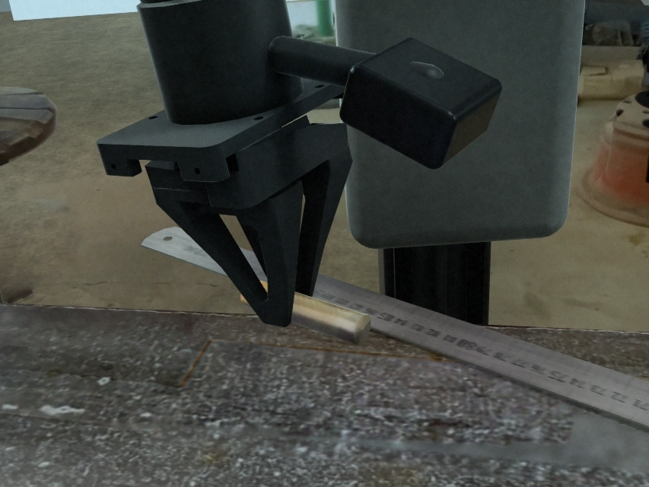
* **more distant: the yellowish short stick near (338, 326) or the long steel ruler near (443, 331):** long steel ruler
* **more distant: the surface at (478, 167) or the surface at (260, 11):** surface at (478, 167)
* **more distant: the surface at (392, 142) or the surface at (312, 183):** surface at (312, 183)
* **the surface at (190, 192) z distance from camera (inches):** 13.3
